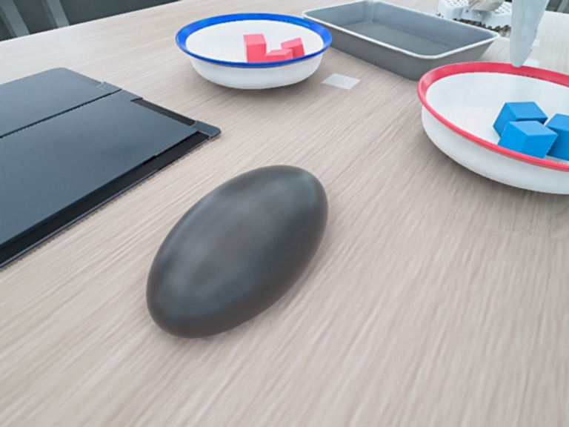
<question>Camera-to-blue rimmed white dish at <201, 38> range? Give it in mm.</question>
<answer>315 millimeters</answer>
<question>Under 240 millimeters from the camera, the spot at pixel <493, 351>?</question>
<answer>Yep</answer>
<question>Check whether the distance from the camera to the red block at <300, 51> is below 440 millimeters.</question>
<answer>Yep</answer>
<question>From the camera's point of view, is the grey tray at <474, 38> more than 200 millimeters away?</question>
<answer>Yep</answer>
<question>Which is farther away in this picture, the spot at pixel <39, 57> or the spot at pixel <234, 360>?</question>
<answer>The spot at pixel <39, 57></answer>
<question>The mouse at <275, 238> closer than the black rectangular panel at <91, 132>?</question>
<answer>Yep</answer>
